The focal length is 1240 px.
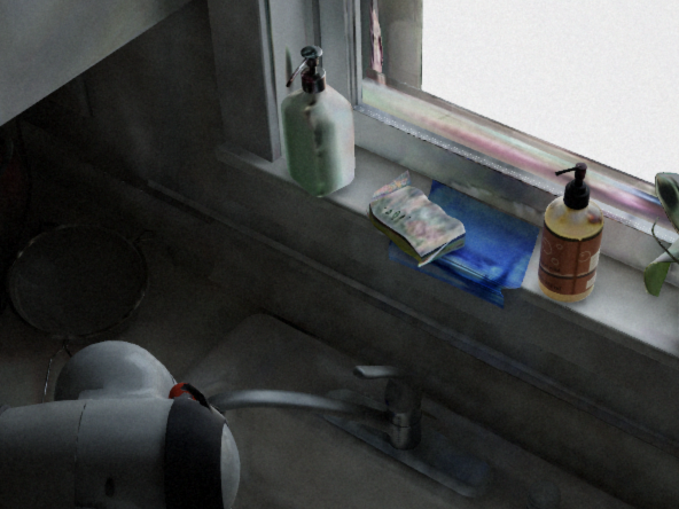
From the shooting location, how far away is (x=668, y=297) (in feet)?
4.676

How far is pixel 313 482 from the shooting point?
1.699 meters

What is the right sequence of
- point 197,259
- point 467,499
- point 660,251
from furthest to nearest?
1. point 197,259
2. point 467,499
3. point 660,251

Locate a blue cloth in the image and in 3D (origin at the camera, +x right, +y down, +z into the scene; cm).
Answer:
(496, 247), at (18.8, -0.9, 149.3)

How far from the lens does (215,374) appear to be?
5.551ft

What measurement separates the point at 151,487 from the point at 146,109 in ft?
3.205

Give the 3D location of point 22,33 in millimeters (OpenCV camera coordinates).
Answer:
(-342, -238, 1337)

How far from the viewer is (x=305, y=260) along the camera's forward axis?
5.704ft

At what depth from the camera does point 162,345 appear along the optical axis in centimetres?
175.5

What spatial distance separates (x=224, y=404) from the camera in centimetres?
146.4

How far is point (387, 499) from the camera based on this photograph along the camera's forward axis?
1614mm

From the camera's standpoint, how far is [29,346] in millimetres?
1761

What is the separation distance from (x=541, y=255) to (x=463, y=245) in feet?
0.392

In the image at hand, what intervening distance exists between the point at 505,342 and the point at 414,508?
24.3cm

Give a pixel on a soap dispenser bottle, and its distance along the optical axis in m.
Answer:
(326, 166), 1.531 m

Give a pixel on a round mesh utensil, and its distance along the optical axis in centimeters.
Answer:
[92, 269], 183.7 centimeters

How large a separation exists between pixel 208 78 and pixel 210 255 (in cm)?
31.3

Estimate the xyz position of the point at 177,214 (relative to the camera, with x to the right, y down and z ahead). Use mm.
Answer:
(-241, -59, 1842)

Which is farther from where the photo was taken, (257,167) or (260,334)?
(260,334)

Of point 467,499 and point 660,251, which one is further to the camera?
point 467,499
